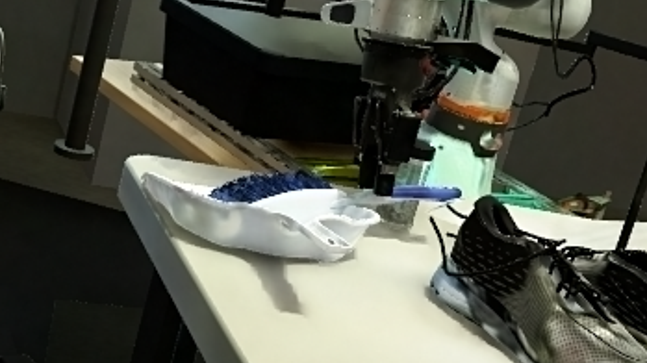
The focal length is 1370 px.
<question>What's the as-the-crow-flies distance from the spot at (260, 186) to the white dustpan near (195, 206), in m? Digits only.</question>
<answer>0.12</answer>
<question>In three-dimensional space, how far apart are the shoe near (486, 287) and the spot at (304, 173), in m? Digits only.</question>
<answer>0.74</answer>
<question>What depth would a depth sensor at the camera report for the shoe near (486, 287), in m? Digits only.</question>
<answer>1.39</answer>
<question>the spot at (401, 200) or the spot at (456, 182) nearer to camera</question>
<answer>spot at (401, 200)</answer>
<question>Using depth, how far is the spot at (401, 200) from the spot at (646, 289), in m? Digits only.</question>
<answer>0.31</answer>
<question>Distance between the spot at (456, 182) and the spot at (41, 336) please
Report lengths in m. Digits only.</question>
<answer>1.35</answer>
